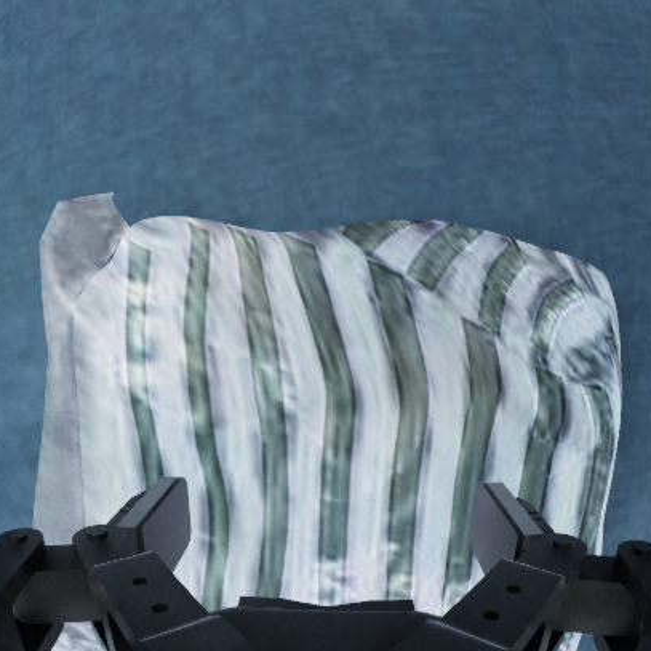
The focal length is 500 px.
Q: Camera-to-point (464, 584) range in mm?
A: About 165 millimeters.
Q: From where this photo was taken, how far away is point (562, 434) in mm?
A: About 161 millimeters.
Q: Camera-to-point (546, 250) range in mm?
A: About 182 millimeters.
Q: How far does point (335, 291) sit from point (163, 603) in mm?
A: About 126 millimeters.
Q: Report the depth value at point (176, 631). (Unit: mm)
A: About 56 millimeters.
Q: Estimate the distance that separates point (464, 584) and point (546, 250). (Unit: mm)
A: About 131 millimeters.
Q: Say which is more distant from the camera: point (335, 291) or point (163, 603).
A: Point (335, 291).
